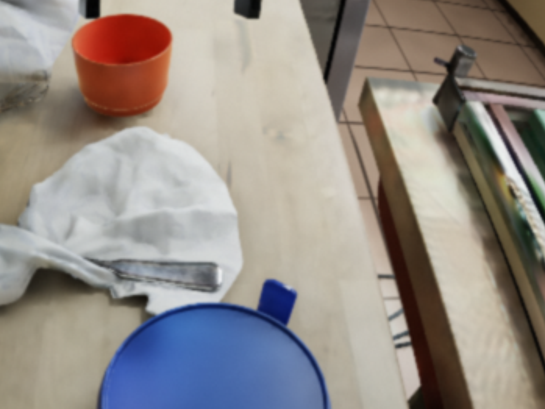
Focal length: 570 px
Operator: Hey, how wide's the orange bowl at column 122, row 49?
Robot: That'd be about 2.7in.
